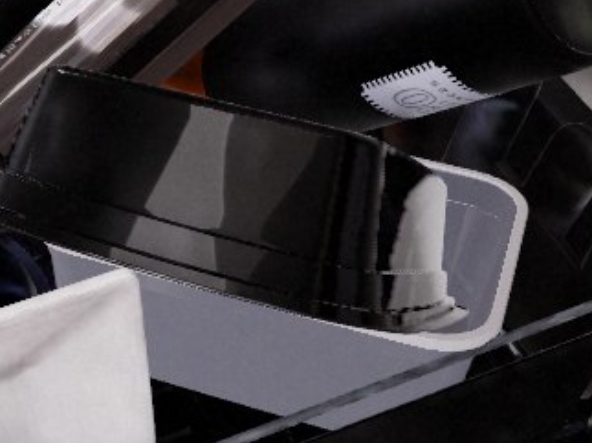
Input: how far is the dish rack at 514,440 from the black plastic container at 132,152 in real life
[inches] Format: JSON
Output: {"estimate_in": 8.7}
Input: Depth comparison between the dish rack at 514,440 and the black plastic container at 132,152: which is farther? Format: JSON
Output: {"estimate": "dish rack"}
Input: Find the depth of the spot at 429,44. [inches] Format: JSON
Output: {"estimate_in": 15.9}
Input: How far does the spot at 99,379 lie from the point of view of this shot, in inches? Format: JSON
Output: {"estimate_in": 11.7}
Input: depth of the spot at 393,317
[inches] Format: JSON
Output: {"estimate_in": 11.4}
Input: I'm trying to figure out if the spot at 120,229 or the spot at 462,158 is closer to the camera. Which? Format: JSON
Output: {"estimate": "spot at 120,229"}
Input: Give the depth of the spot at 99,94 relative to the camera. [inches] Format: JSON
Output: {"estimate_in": 11.9}
